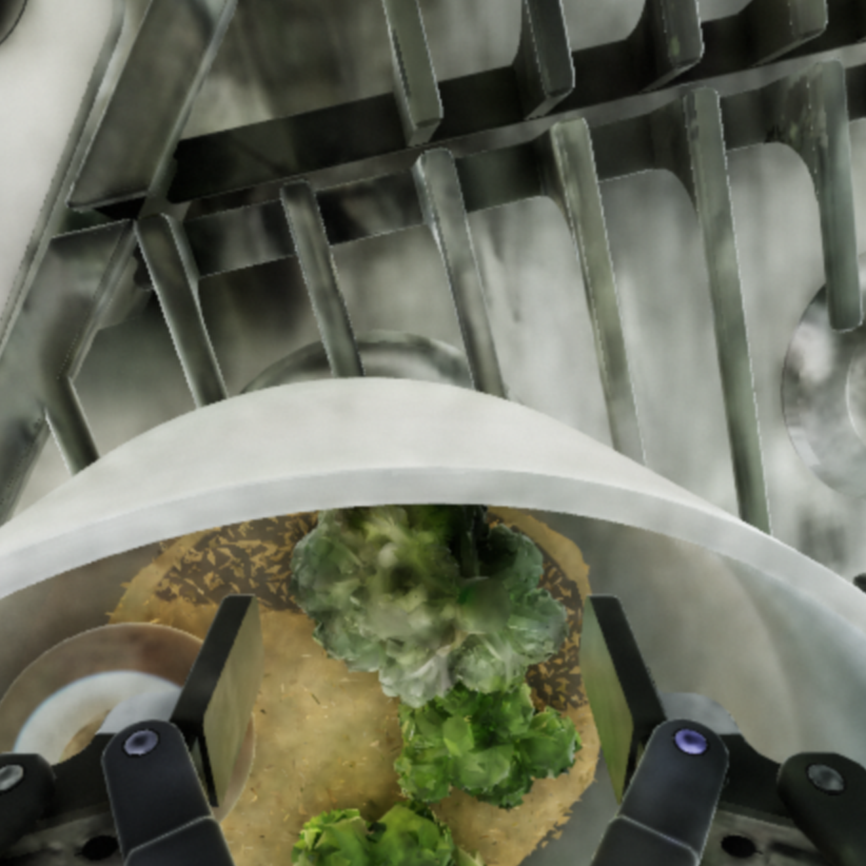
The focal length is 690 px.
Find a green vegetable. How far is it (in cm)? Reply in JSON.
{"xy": [417, 560], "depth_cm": 15.3}
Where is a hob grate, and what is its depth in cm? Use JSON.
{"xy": [8, 425], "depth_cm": 16.8}
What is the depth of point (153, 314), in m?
0.228
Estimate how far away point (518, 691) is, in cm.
18.1
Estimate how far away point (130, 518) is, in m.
0.066
